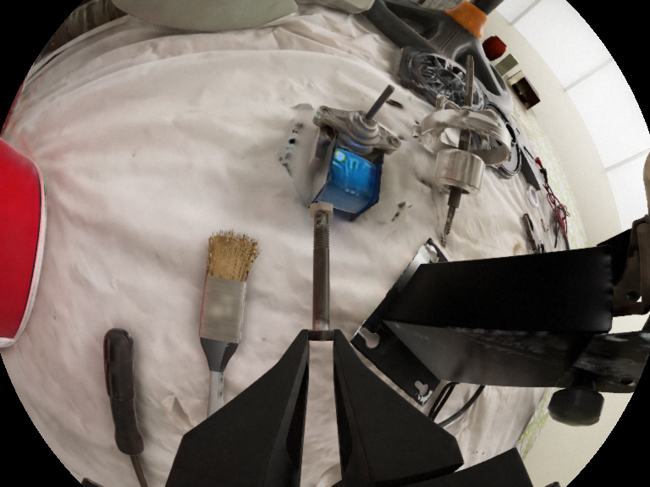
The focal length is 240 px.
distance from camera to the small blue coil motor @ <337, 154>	13.3 cm.
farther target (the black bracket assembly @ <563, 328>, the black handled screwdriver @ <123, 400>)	The black handled screwdriver.
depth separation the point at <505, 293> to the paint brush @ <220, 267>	3.3 cm.
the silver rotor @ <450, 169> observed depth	16.3 cm.
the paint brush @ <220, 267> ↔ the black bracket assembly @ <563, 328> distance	16.7 cm.
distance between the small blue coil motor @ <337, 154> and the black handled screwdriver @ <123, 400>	19.4 cm.
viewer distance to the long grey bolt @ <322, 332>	9.4 cm.
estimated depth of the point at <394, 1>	27.4 cm.
